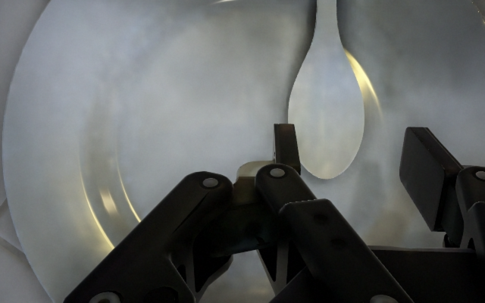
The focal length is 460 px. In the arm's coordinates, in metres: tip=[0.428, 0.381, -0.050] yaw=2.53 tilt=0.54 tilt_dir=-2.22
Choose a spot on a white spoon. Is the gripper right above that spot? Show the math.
White spoon: at (333, 137)
Spot straight below the gripper: (332, 153)
Gap right in the picture ~ 0.000 m
Gap up in the picture ~ 0.006 m
Picture right, in the arm's axes = (cos(yaw), sin(yaw)) = (cos(2.53), sin(2.53)) = (-0.819, 0.574)
Picture up, in the arm's axes = (-sin(yaw), cos(yaw)) = (-0.574, -0.819)
Move = gap right * picture right + gap up * picture up = 0.000 * (-0.819, 0.574) + 0.006 * (-0.574, -0.819) = (-0.003, -0.005) m
Goal = tip + move = (0.428, 0.381) + (-0.003, -0.005) = (0.425, 0.376) m
Distance to move = sqrt((-0.003)**2 + (-0.005)**2) = 0.006 m
Lined up (within 0.02 m)? 0.006 < 0.02, so yes
